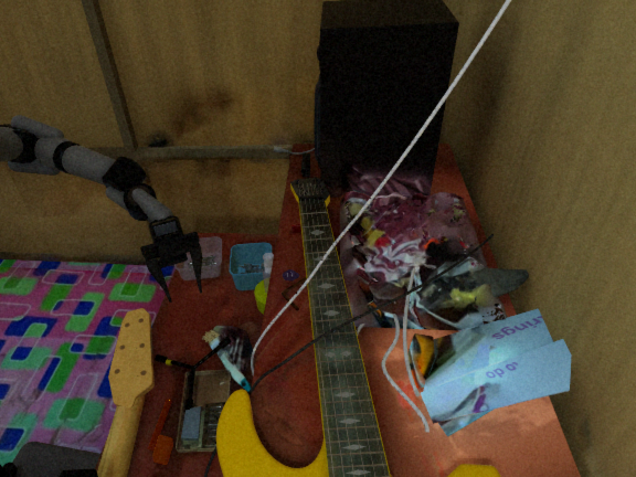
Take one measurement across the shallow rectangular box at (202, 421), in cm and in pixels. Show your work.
Actual size ≈ 15.8 cm
Endpoints: (199, 451), (210, 370)
Size in the image = √((210 − 199)² + (451 − 370)²) = 82 px
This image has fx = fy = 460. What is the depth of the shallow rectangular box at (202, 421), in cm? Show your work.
Distance = focal length × actual size / size in the image = 460 × 15.8 / 82 = 88.6 cm
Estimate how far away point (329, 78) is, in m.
0.748
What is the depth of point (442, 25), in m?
0.680
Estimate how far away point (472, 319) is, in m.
0.617
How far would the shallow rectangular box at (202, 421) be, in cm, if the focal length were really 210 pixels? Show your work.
Distance = focal length × actual size / size in the image = 210 × 15.8 / 82 = 40.5 cm
